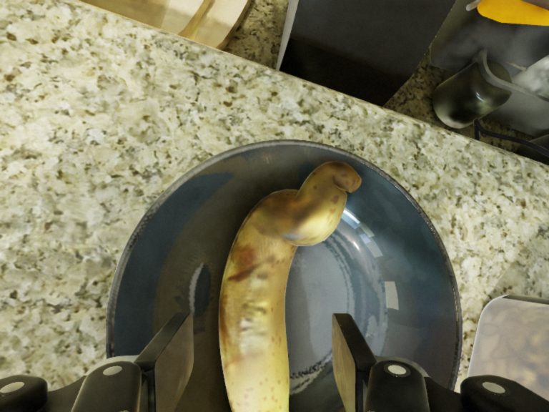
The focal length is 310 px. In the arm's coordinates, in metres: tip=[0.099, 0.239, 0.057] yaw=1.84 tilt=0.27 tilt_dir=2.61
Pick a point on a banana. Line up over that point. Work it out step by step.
Banana: at (246, 276)
Where the gripper would land: (248, 312)
Error right in the image ~ 0.000 m
Error up in the image ~ 0.019 m
Image right, in the arm's axes = (cos(yaw), sin(yaw)) = (cos(1.84), sin(1.84)) = (-0.266, 0.964)
Image up, in the arm's axes = (-sin(yaw), cos(yaw)) = (-0.964, -0.266)
Move = error right * image right + error up * image up = 0.000 * (-0.266, 0.964) + 0.019 * (-0.964, -0.266) = (-0.018, -0.005) m
New position = tip + move = (0.099, 0.239) + (-0.018, -0.005) = (0.081, 0.234) m
Length of the move = sqrt((-0.018)**2 + (-0.005)**2) = 0.019 m
Lined up to begin with (within 0.02 m)? 0.019 < 0.02, so yes
